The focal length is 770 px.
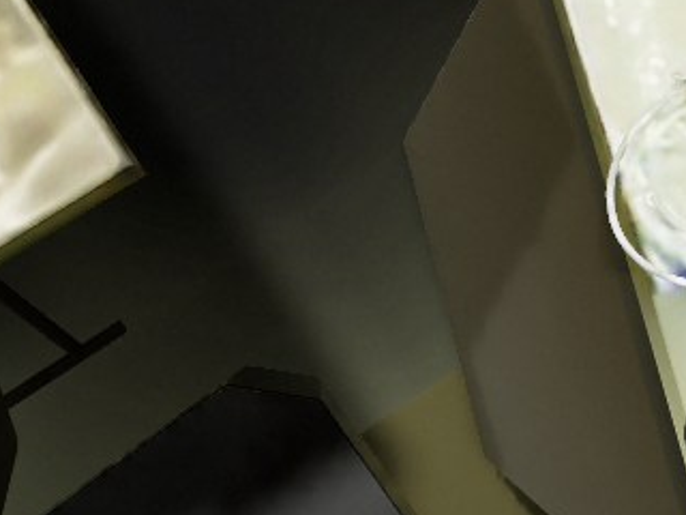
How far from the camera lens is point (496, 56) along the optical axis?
50.5cm

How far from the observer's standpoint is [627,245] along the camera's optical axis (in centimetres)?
36.4

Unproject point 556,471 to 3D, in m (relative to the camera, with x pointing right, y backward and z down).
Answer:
(0.170, -0.622, 0.169)

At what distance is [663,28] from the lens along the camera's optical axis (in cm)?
37.3

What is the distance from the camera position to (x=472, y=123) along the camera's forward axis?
0.61 m

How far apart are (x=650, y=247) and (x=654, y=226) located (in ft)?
0.03

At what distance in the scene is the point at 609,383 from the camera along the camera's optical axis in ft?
1.48

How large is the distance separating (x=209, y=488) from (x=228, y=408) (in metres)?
0.07

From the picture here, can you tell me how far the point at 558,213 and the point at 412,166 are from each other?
48.1 centimetres

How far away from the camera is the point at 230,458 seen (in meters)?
0.70

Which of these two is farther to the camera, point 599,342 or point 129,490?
point 129,490

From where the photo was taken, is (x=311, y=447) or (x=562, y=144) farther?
(x=311, y=447)

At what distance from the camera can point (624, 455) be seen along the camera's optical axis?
0.46 meters

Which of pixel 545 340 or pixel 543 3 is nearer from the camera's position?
pixel 543 3

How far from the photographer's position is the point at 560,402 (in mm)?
561

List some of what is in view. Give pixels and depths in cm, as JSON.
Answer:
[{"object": "white cable", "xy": [609, 196], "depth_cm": 36.5}]

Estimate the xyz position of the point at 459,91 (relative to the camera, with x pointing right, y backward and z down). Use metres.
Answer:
(0.095, -0.621, -0.136)

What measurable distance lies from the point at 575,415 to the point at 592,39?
27.1 centimetres
